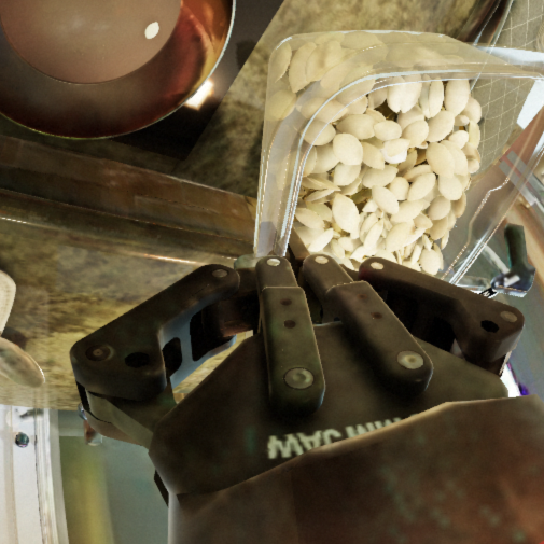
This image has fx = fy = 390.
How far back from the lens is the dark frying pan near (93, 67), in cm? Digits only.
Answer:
24.7
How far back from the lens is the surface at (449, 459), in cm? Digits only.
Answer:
3.9
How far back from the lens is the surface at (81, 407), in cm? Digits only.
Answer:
51.8
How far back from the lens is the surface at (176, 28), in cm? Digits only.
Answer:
24.6
